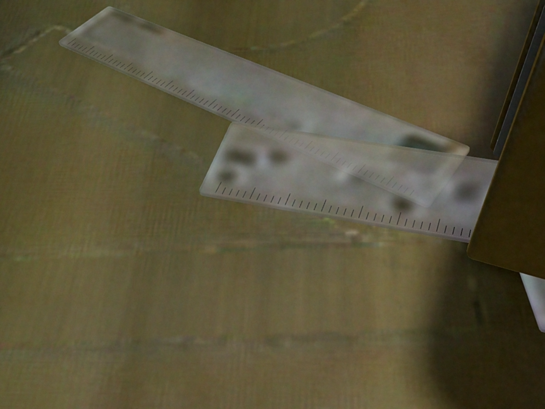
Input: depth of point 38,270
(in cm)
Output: Approx. 22.9 cm.
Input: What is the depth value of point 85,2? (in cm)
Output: Approx. 32.5 cm.
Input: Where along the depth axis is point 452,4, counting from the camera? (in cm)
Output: Approx. 30.4 cm.
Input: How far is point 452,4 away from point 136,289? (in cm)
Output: Approx. 16.9 cm.
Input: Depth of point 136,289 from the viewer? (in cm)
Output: Approx. 22.1 cm.
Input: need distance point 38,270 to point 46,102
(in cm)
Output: Approx. 7.8 cm.
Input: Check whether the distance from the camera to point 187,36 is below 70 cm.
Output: Yes.
